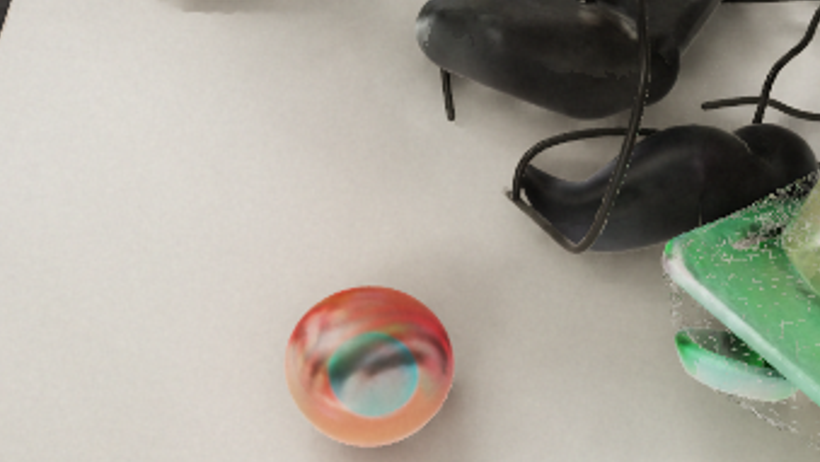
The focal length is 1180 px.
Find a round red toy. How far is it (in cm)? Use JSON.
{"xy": [354, 380], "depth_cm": 40.6}
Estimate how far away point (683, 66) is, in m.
0.537
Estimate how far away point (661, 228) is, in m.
0.461
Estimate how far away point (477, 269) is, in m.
0.482
